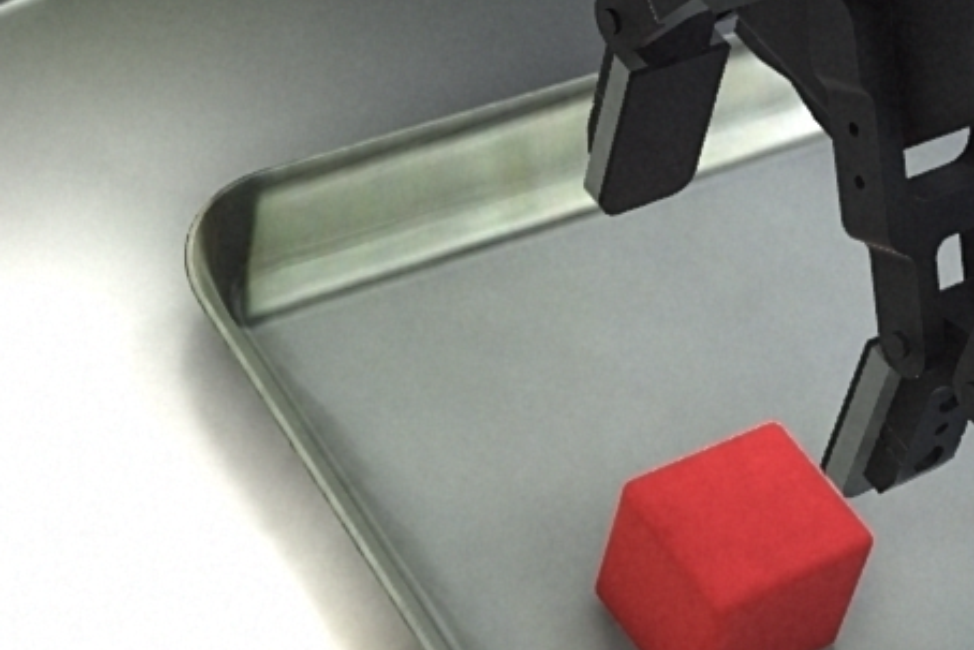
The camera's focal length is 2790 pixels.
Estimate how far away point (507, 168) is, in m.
0.66
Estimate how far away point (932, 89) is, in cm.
43.6
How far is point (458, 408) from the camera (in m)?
0.61
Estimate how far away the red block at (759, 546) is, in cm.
58.4
